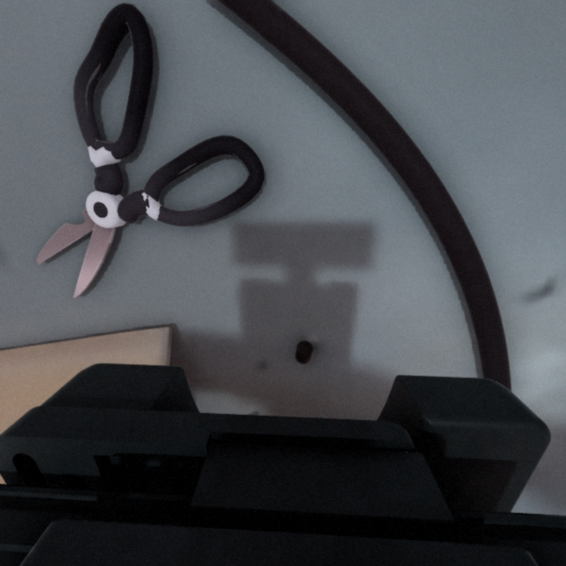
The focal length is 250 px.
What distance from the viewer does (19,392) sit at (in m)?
0.214

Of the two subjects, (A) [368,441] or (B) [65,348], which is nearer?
(A) [368,441]

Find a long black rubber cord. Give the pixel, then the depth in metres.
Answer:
(413, 158), 0.133 metres

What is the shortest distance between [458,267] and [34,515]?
18.8cm

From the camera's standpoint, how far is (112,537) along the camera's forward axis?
24mm

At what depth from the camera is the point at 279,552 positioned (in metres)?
0.023

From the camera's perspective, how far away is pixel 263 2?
0.120 metres

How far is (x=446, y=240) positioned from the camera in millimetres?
147

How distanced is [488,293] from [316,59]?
0.535ft

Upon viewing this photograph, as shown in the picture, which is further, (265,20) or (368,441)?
(265,20)

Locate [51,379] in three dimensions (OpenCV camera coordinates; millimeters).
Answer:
(-196, 82, 210)

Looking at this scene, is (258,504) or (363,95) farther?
(363,95)

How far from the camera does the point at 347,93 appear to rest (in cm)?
12.8

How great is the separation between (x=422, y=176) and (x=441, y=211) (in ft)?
0.075

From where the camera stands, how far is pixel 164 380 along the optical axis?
0.045 metres

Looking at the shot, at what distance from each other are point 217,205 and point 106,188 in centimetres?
7.6

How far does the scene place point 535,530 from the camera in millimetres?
31

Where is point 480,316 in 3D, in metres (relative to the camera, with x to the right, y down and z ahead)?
(0.126, 0.021, 0.159)
